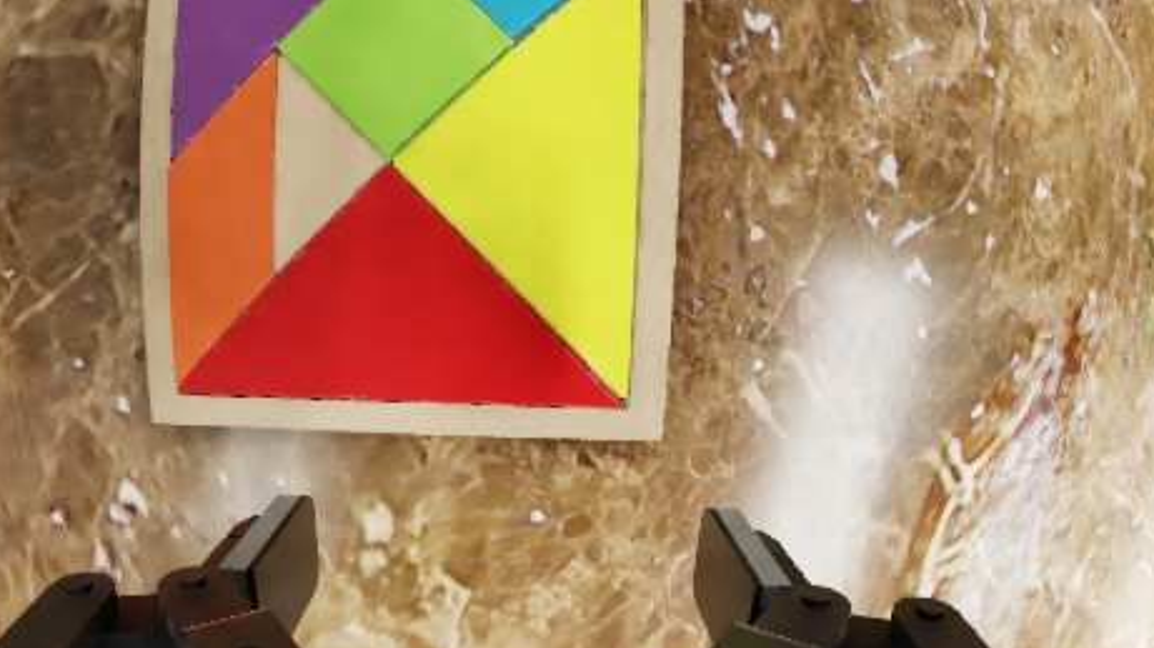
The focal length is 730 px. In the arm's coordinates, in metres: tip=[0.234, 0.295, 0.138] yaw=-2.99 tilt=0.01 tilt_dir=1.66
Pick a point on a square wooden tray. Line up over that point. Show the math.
Square wooden tray: pixel (654, 246)
Where the gripper would land: (511, 434)
Error right in the image ~ 0.038 m
Error up in the image ~ 0.060 m
Image right, in the arm's axes = (cos(yaw), sin(yaw)) = (cos(-2.99), sin(-2.99)) = (-0.989, -0.151)
Image up, in the arm's axes = (-sin(yaw), cos(yaw)) = (0.151, -0.989)
Move = error right * image right + error up * image up = 0.038 * (-0.989, -0.151) + 0.060 * (0.151, -0.989) = (-0.029, -0.065) m
Target = tip + move = (0.234, 0.295) + (-0.029, -0.065) = (0.205, 0.230) m
Distance to move = sqrt((-0.029)**2 + (-0.065)**2) = 0.071 m
Lined up before moving (within 0.02 m)? 0.071 >= 0.02, so no
